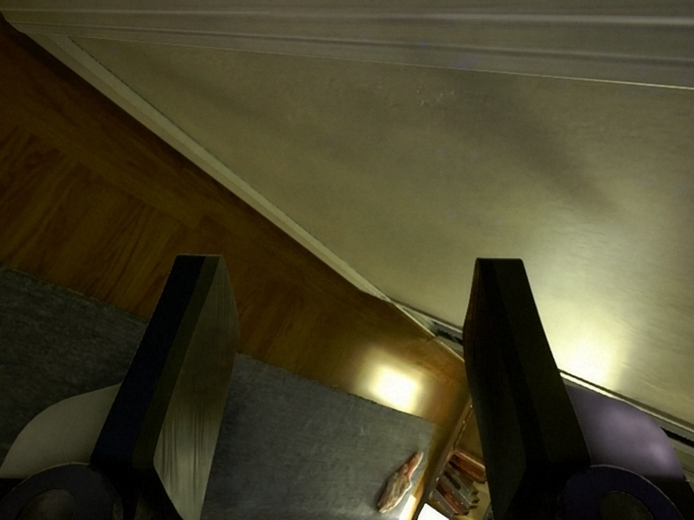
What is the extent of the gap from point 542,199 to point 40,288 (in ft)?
3.199

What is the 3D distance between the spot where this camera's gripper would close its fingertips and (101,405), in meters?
0.044

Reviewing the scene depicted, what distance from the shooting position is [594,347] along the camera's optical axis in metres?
1.008

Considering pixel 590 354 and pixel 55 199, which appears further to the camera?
pixel 590 354

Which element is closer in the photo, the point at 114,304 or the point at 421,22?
the point at 421,22

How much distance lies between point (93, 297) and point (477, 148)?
37.60 inches

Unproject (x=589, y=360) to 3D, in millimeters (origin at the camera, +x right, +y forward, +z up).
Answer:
(569, 1150, -236)

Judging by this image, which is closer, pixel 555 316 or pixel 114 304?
pixel 555 316

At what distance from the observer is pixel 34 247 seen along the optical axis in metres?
1.006

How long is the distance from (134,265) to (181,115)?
423mm

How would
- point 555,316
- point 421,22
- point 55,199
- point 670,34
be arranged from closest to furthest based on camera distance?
point 670,34
point 421,22
point 555,316
point 55,199

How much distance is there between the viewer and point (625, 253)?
542mm

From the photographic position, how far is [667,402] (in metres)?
1.153

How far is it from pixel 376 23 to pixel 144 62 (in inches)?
19.92

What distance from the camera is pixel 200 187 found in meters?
1.245

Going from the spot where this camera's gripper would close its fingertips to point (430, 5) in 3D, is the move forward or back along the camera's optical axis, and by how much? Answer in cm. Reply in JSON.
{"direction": "forward", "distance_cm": 24.0}

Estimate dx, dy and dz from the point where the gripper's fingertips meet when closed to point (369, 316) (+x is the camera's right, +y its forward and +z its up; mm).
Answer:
(90, 1913, -221)

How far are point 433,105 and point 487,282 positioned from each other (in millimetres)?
412

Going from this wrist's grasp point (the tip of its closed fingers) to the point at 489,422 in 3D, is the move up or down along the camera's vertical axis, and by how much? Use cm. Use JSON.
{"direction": "down", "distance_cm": 1.9}

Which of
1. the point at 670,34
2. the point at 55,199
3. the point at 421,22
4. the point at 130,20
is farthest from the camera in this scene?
the point at 55,199

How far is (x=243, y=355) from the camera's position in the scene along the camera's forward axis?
1525 millimetres

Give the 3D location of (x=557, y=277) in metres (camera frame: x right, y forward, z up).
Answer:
(0.311, 0.728, -0.026)

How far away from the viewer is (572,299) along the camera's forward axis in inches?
30.98

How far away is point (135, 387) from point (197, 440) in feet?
0.047

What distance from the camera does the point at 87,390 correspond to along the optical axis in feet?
3.849

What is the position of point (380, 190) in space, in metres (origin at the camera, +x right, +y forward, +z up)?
(0.052, 0.755, 0.106)

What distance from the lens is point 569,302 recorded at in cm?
81.2
